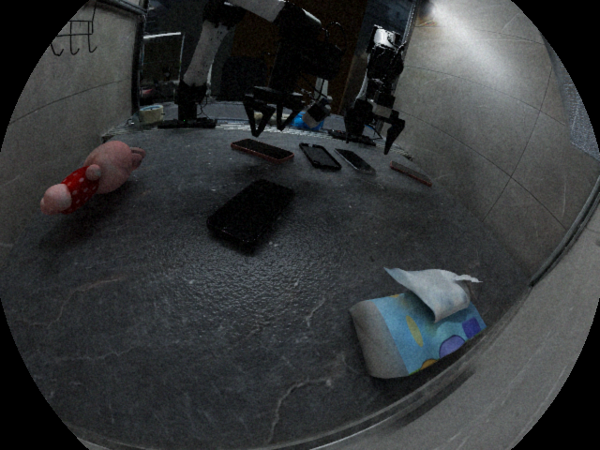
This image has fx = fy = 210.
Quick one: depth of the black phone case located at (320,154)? approx. 54.6 centimetres
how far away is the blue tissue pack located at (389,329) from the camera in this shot approx. 14.1 centimetres
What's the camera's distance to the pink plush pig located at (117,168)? approx. 23.1 centimetres
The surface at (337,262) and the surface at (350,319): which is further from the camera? the surface at (337,262)
